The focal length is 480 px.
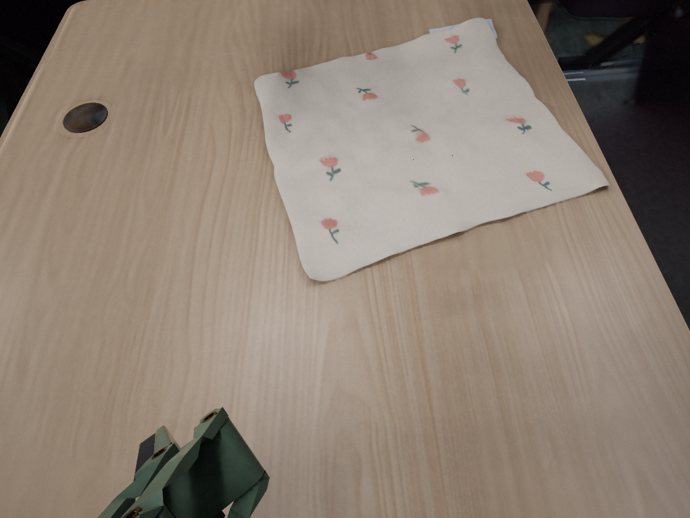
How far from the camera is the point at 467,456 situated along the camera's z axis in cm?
30.3

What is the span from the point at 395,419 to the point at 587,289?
17.9 cm

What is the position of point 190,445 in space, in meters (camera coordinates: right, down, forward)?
(-0.051, 0.061, 0.157)

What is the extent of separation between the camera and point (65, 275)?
399 millimetres

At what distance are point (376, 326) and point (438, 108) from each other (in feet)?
0.813

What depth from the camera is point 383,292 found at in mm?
373

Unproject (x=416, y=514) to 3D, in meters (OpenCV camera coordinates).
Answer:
(0.043, 0.153, 0.287)

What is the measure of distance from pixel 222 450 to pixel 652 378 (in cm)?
29.6

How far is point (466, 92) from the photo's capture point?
0.494 metres

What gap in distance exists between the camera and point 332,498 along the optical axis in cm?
29.4

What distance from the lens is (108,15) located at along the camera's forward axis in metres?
0.629

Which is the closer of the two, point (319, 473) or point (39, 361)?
point (319, 473)

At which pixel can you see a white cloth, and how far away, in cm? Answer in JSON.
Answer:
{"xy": [434, 139], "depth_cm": 45.8}

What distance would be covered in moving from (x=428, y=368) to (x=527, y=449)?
0.260ft

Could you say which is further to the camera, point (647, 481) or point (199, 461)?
point (647, 481)

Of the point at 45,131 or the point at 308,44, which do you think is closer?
the point at 45,131

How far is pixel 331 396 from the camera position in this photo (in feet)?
1.081

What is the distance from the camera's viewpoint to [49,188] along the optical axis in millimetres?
457
